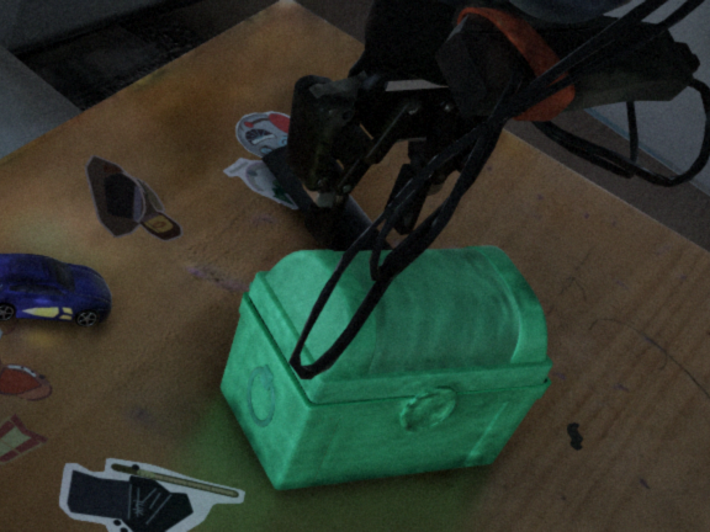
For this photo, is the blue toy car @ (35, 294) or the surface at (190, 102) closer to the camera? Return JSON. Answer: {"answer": "blue toy car @ (35, 294)"}
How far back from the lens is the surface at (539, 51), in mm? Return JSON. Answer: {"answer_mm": 801}
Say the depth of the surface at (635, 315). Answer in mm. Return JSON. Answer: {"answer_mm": 1019}
